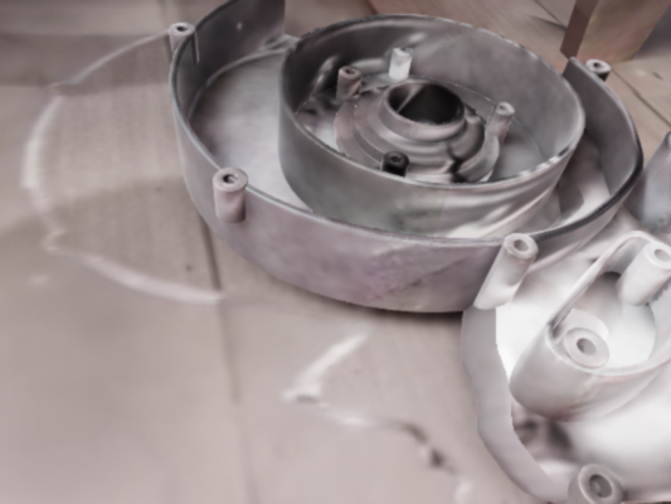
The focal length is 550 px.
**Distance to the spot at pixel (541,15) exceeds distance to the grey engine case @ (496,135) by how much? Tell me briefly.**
17.6 centimeters.

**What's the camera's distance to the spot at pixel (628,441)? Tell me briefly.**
The depth is 21.3 centimeters.

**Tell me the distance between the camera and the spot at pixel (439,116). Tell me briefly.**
33.6 centimeters or so.

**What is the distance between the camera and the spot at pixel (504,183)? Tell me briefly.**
It's 25.2 centimeters away.

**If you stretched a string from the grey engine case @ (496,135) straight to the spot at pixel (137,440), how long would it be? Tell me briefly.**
Roughly 25.7 centimeters in a straight line.

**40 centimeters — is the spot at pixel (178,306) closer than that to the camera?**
Yes.

